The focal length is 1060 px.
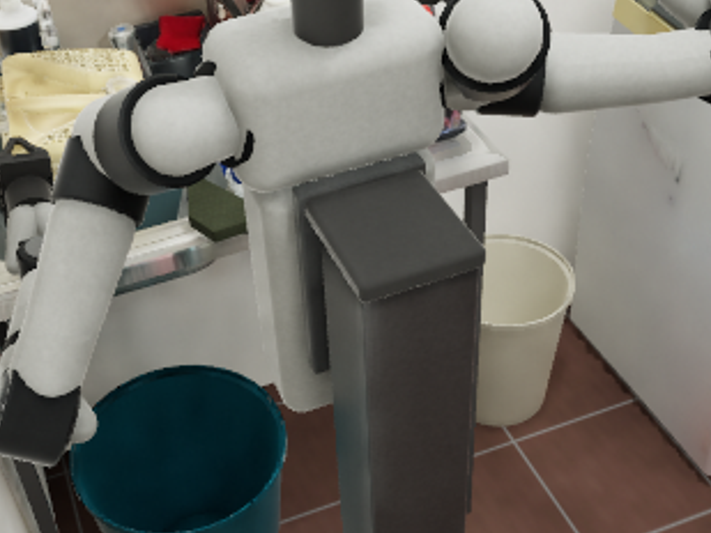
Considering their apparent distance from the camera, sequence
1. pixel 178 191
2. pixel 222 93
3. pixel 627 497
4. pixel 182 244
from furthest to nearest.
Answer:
pixel 627 497, pixel 178 191, pixel 182 244, pixel 222 93

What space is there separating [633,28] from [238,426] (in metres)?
1.013

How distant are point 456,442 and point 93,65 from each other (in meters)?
0.823

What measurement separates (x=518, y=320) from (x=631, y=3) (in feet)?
2.469

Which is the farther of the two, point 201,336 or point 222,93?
point 201,336

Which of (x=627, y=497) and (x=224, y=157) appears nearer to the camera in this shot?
(x=224, y=157)

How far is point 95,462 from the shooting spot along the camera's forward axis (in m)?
1.862

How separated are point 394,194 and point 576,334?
1669mm

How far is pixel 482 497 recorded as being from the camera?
214.9cm

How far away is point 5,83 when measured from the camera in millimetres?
1454

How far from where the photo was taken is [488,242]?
2257 mm

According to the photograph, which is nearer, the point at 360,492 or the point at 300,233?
the point at 300,233

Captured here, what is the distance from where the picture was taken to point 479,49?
862 millimetres

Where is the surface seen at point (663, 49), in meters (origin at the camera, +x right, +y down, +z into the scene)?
(0.295, -0.209, 1.042)

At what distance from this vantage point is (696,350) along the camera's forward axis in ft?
6.694

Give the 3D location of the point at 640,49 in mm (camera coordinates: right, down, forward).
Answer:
(273, -209, 1040)

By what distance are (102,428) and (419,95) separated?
3.844 ft

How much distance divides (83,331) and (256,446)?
107.4cm

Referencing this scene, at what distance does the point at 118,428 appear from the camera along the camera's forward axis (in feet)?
6.275

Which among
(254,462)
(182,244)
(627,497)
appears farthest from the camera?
(627,497)

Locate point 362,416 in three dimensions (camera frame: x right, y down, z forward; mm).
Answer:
(6, 133, 942)

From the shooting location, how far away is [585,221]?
2.266 metres

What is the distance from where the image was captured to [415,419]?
94.7cm
